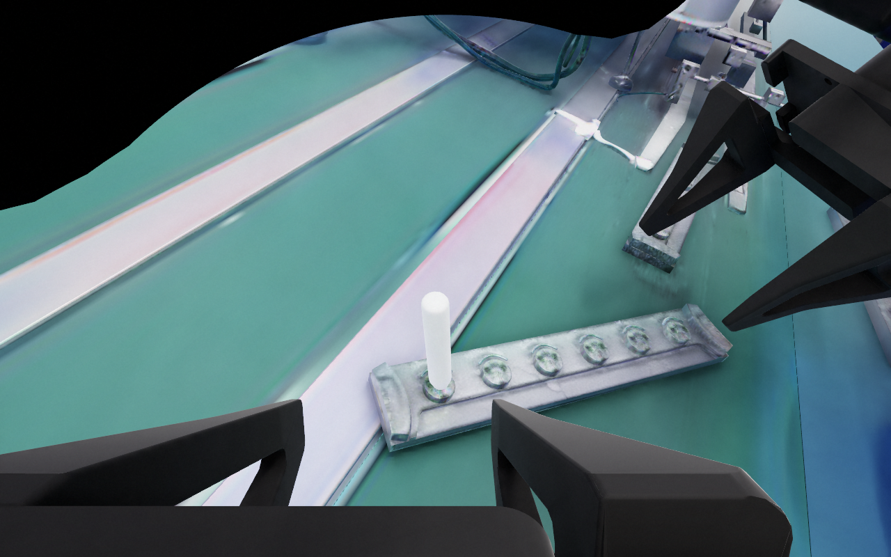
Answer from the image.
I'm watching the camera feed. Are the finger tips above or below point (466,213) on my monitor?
Below.
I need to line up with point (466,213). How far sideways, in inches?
Right 1.1 inches.
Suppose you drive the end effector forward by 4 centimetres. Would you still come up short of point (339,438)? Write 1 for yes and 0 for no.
1
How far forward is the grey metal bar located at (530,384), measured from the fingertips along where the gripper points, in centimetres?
Around 11.2 centimetres.
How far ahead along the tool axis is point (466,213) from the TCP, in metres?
Around 0.241 metres.
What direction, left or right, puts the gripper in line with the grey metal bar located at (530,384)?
Right.
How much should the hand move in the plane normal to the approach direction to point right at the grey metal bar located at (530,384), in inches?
Right 2.2 inches, down 1.7 inches.
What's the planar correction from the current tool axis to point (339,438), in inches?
Left 1.4 inches, down 2.1 inches.
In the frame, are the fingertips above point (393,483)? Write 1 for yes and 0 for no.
1.
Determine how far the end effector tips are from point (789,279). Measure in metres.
Around 0.176 metres.
